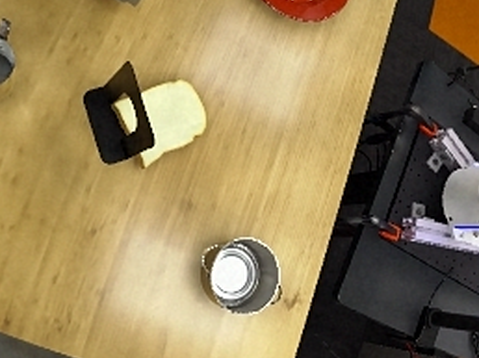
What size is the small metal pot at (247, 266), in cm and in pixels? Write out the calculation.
Real span ~ 12.9 cm
Opposite edges: (200, 280), (280, 273)
Apparent span = sqrt((280 - 200)**2 + (280 - 273)**2) = 80 px
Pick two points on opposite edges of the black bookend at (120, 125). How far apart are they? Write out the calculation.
Real span ~ 11.5 cm
Opposite edges: (107, 83), (130, 157)
Apparent span = sqrt((130 - 107)**2 + (157 - 83)**2) = 77 px
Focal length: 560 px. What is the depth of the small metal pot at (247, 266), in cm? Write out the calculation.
Depth = focal length * real span / apparent span = 560 * 12.9 / 80 = 90.3 cm
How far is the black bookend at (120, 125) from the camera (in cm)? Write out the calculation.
Depth = focal length * real span / apparent span = 560 * 11.5 / 77 = 83.6 cm
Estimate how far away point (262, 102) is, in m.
0.97
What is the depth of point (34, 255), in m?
0.72
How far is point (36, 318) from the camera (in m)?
0.71
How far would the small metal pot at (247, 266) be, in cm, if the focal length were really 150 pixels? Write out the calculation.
Depth = focal length * real span / apparent span = 150 * 12.9 / 80 = 24.2 cm
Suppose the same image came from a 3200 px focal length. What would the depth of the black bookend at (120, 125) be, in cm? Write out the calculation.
Depth = focal length * real span / apparent span = 3200 * 11.5 / 77 = 477.9 cm
